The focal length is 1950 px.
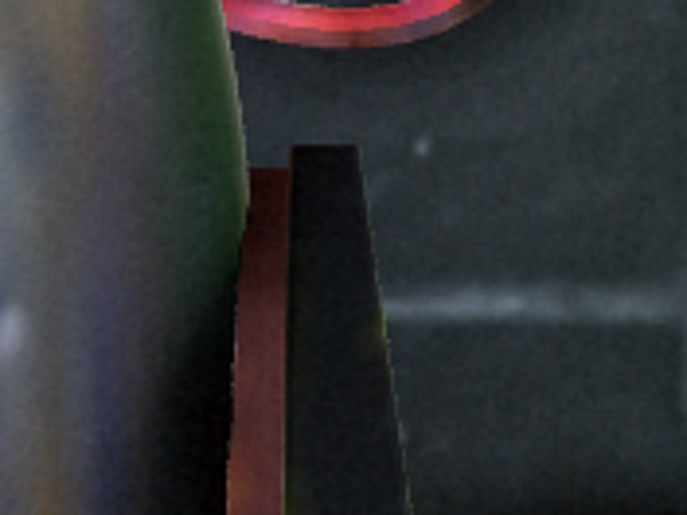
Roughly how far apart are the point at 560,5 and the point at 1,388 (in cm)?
10.5

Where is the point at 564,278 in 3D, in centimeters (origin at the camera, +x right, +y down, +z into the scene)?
(2.3, 0.2, 20.4)

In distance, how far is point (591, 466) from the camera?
0.21 m

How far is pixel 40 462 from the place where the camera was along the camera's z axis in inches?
4.40

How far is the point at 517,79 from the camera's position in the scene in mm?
201

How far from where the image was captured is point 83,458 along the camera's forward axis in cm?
11.3

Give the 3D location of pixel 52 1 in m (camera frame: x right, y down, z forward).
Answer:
(-0.017, -0.015, 0.110)

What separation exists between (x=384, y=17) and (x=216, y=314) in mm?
81

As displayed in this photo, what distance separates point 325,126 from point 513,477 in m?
0.04

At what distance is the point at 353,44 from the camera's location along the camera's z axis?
19.5 cm

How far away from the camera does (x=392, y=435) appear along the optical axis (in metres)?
0.11

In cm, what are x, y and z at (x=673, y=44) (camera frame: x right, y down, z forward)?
(3.4, -2.2, 20.3)

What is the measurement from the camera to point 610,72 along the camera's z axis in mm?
202

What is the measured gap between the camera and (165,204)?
4.51 inches

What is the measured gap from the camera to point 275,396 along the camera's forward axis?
11.1cm
